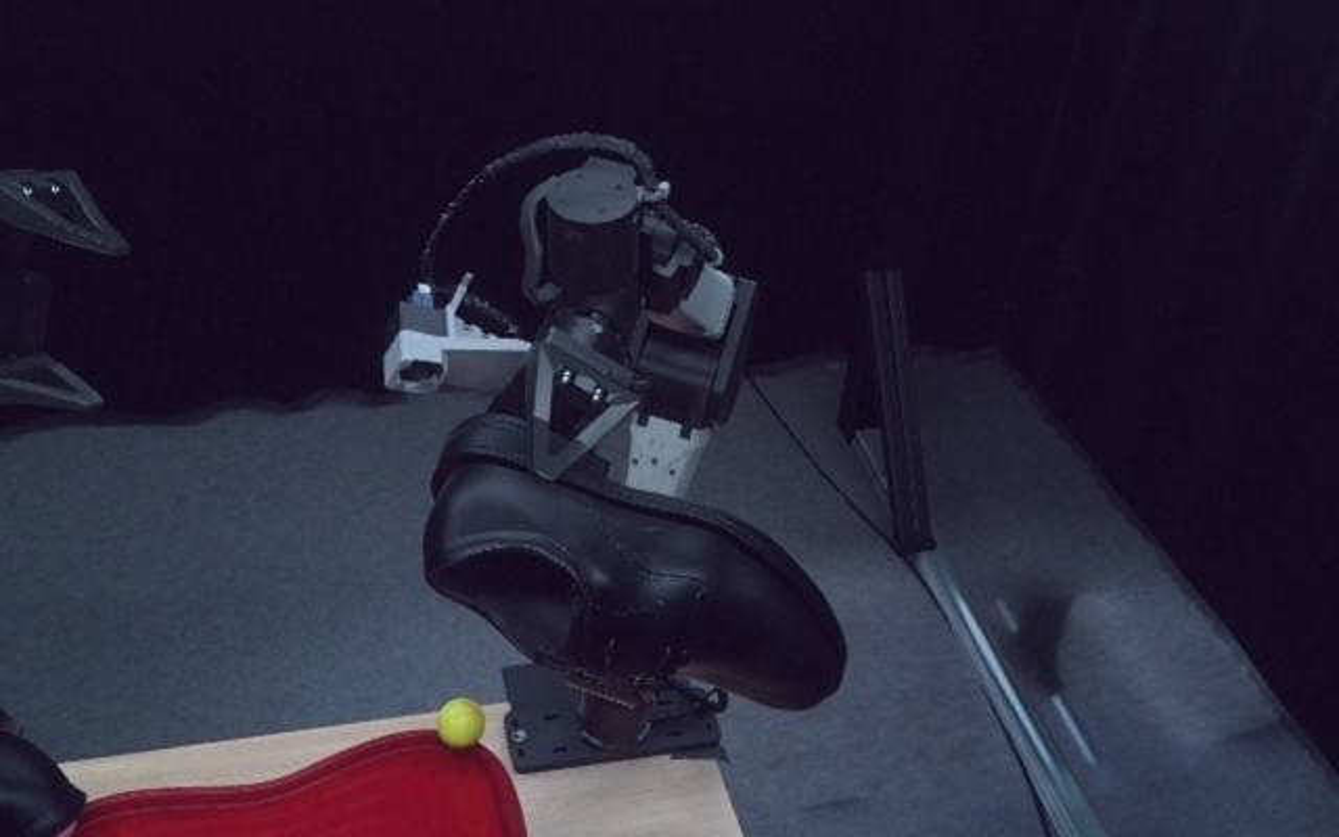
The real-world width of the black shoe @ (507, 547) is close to 11.7 cm.
